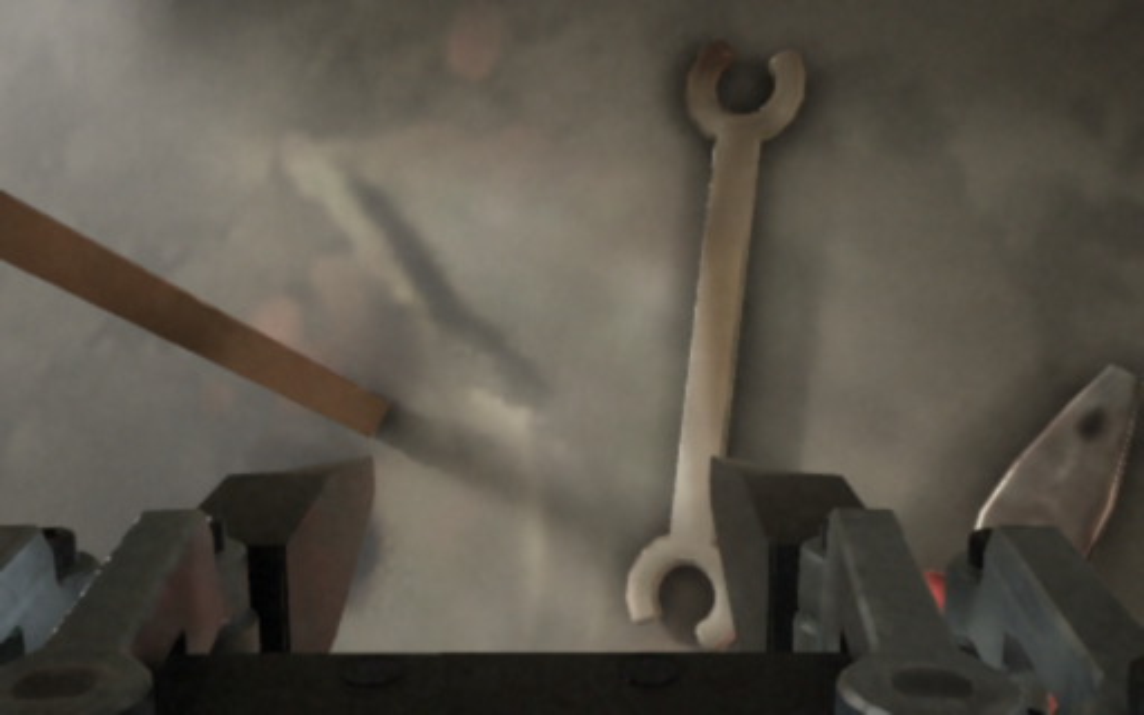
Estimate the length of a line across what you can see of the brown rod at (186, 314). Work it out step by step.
Physical span ≈ 1.3 cm
Edges: (171, 341), (196, 297)
Apparent span = √((196 - 171)² + (341 - 297)²) = 51 px
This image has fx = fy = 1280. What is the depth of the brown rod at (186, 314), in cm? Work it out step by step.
Depth = focal length · physical span / apparent span = 1280 · 1.3 / 51 = 32.6 cm
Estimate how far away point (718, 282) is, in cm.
38.4
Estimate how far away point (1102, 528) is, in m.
0.333
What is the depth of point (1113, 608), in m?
0.088
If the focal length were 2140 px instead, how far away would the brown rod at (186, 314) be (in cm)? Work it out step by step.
Depth = focal length · physical span / apparent span = 2140 · 1.3 / 51 = 54.5 cm
